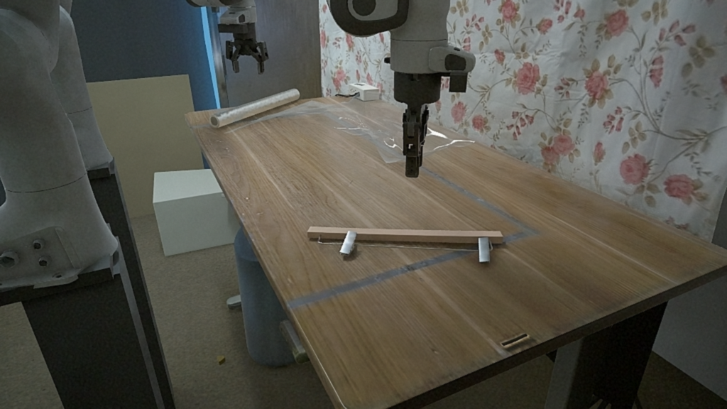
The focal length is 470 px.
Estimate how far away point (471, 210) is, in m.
0.964
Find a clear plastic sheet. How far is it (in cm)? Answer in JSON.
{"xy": [376, 134], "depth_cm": 126.4}
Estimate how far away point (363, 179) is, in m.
1.120
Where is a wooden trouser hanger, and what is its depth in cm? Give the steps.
Location: (495, 236)
Edge pixels: (318, 243), (492, 247)
Span in pixels = √((492 − 318)² + (247 − 243)²) = 174 px
True span ≈ 29.9 cm
Depth = focal length × true span ÷ span in pixels = 470 × 29.9 ÷ 174 = 80.8 cm
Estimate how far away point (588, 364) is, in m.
0.743
